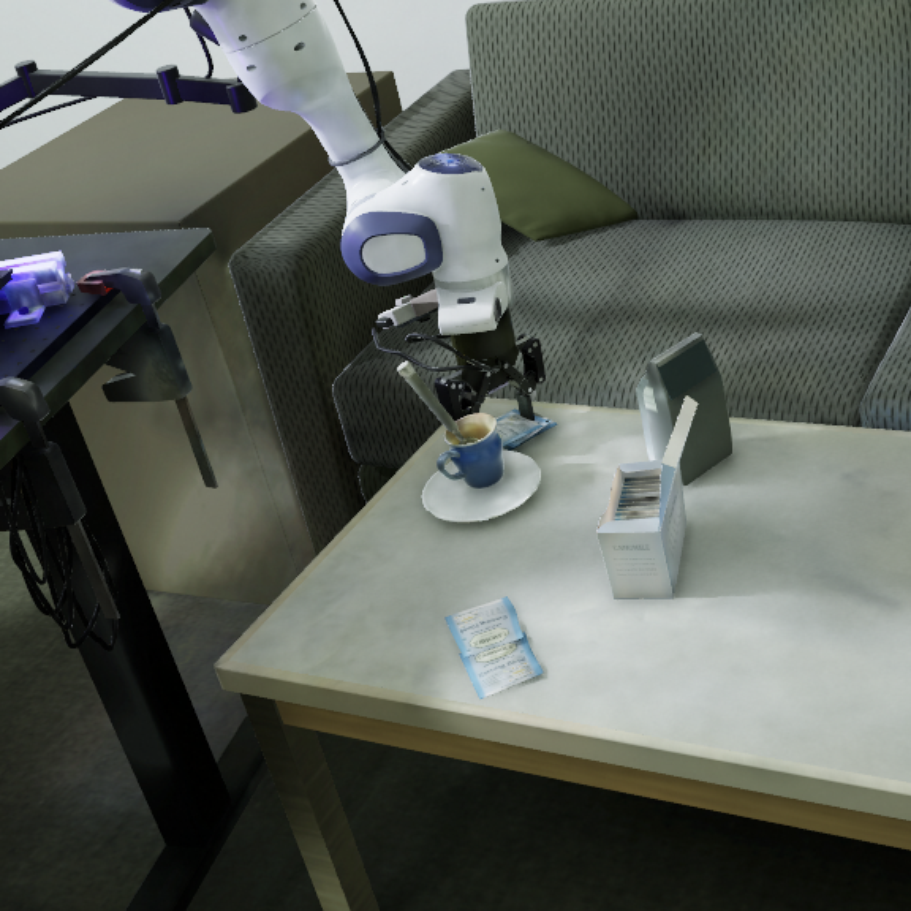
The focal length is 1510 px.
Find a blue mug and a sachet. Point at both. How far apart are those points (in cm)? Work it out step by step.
Blue mug: pixel (470, 464), depth ~ 172.9 cm
Sachet: pixel (502, 622), depth ~ 153.7 cm
Offset in the image plane ~ 16.7 cm
Depth offset = 172.9 - 153.7 = 19.2 cm
Distance = sqrt(offset in the image plane**2 + depth offset**2) = sqrt(16.7**2 + 19.2**2) = 25.4 cm
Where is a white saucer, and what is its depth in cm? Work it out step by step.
Location: (465, 506)
Opposite edges: (423, 507), (540, 471)
Span in pixels = sqrt((540 - 423)**2 + (507 - 471)**2) = 122 px
True span ~ 14.1 cm
Depth = focal length * true span / span in pixels = 1510 * 14.1 / 122 = 174.5 cm
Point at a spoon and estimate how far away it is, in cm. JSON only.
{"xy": [419, 389], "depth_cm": 172.6}
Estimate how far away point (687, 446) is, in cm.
168.2
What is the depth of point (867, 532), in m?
1.569
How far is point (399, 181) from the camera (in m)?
1.687
